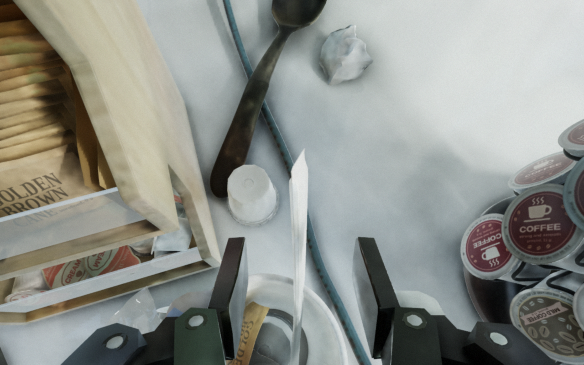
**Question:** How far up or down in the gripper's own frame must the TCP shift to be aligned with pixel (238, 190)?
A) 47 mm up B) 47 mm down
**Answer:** B) 47 mm down

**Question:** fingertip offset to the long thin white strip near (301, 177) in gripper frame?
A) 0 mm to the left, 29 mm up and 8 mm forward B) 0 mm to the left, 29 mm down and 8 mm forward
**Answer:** A) 0 mm to the left, 29 mm up and 8 mm forward

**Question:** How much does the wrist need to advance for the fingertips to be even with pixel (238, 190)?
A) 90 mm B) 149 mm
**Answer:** B) 149 mm

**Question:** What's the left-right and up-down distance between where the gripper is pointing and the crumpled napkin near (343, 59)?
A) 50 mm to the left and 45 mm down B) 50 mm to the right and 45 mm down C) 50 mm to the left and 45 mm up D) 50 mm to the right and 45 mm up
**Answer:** D) 50 mm to the right and 45 mm up

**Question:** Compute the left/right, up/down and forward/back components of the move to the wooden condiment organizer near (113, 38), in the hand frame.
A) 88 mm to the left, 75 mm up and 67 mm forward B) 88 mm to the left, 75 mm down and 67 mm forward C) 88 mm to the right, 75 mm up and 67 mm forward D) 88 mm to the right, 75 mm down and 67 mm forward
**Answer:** A) 88 mm to the left, 75 mm up and 67 mm forward

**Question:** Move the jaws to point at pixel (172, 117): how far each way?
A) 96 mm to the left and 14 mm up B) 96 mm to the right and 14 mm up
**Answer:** A) 96 mm to the left and 14 mm up

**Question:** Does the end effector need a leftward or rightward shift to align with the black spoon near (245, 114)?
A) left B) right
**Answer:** A) left

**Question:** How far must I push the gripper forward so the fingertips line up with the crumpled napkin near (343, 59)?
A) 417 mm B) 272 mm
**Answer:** B) 272 mm

